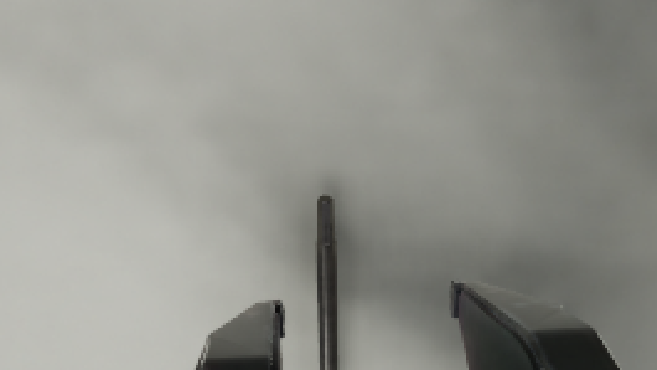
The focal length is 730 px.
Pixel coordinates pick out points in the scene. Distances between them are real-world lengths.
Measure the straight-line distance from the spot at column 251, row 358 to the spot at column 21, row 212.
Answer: 2.4 in
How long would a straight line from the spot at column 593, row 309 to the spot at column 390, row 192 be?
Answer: 1.9 in
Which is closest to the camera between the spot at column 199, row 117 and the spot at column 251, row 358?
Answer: the spot at column 251, row 358
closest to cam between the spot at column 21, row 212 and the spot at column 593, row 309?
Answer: the spot at column 21, row 212
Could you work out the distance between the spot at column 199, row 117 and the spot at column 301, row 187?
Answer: 0.8 in
